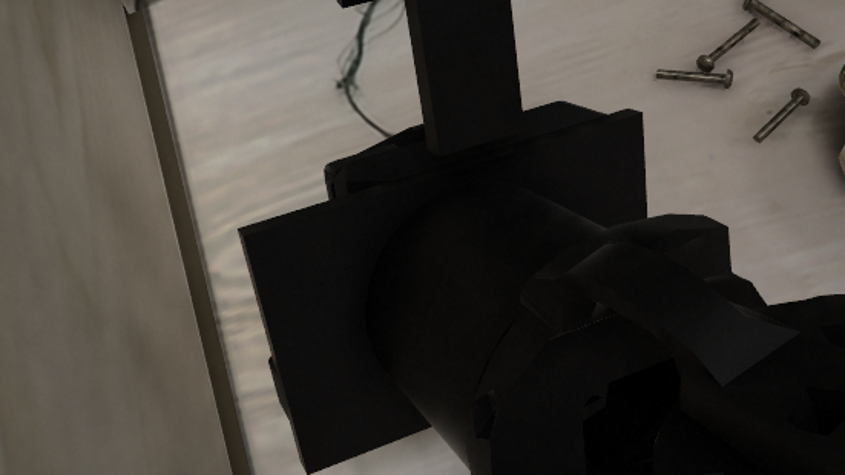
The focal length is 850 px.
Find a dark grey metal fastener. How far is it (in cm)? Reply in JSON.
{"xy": [778, 118], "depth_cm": 32.1}
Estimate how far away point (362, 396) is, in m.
0.206
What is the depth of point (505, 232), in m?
0.168
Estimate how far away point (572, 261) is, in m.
0.132
